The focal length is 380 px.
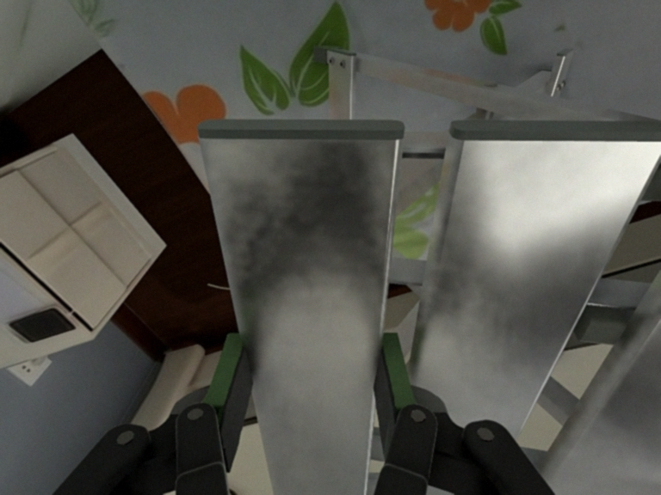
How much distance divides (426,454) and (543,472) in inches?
4.61

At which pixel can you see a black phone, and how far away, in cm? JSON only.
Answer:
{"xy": [35, 329], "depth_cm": 86.9}

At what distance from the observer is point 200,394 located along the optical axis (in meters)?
0.131

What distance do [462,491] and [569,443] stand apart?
0.257 ft

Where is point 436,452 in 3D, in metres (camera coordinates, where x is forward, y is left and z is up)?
(0.110, -0.031, -0.060)

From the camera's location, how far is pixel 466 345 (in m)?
0.140

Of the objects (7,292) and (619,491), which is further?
(7,292)

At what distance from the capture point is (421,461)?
0.102 m

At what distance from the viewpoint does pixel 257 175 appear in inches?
4.13

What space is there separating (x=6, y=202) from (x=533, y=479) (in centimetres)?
104.1

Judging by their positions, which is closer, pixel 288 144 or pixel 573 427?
pixel 288 144

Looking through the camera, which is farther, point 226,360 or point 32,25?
point 32,25

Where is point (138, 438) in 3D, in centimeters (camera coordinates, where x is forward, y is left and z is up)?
(10.9, 5.5, -5.5)

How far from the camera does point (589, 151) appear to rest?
3.82 inches

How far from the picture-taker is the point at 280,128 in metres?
0.098

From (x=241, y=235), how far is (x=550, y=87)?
1.226 ft

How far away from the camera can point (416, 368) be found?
15.0 centimetres

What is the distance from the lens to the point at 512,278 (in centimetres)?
12.1
